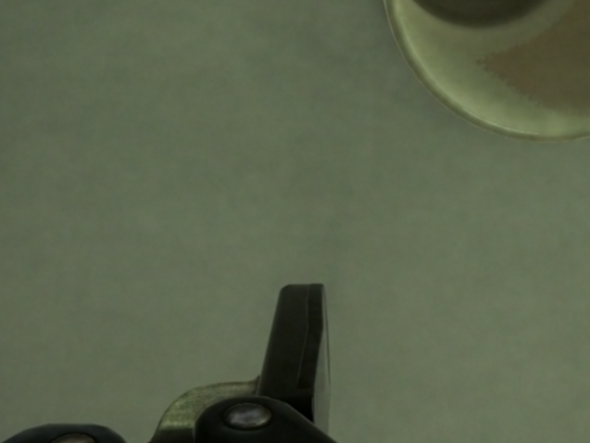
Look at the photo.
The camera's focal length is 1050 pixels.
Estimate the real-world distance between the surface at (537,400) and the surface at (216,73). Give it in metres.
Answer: 0.171m
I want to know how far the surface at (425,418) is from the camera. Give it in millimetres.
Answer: 395mm
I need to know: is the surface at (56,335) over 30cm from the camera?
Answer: yes
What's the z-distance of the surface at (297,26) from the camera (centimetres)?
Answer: 34.2cm
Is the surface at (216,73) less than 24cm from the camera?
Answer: no
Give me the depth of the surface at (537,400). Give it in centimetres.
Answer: 39.3cm
